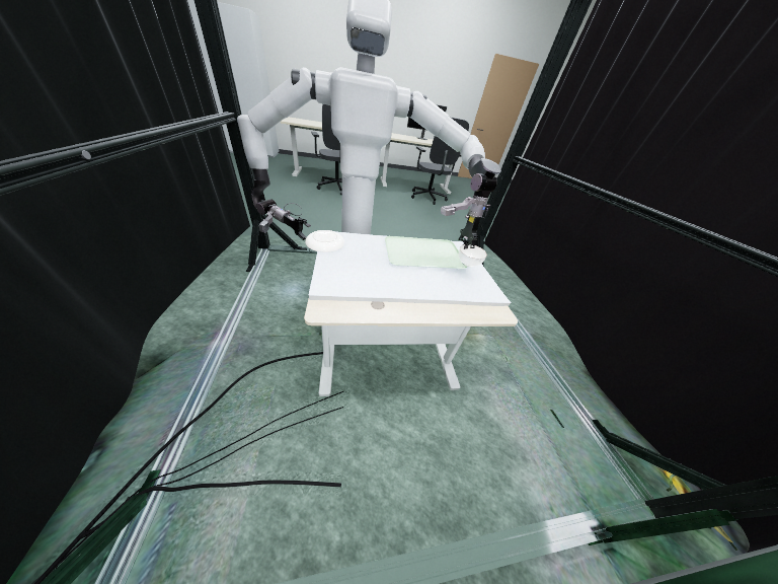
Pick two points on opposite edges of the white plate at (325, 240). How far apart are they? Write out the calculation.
Physical span ~ 17.3 cm
Opposite edges: (305, 241), (344, 241)
Span in pixels = 344 - 305 = 39 px
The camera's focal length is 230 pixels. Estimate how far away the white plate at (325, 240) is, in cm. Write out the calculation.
Distance from the camera = focal length * physical span / span in pixels = 230 * 17.3 / 39 = 102.0 cm
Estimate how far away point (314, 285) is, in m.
0.842
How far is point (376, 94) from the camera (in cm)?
88.7
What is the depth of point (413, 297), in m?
0.872
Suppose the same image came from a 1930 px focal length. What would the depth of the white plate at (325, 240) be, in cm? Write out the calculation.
Distance from the camera = focal length * physical span / span in pixels = 1930 * 17.3 / 39 = 856.1 cm
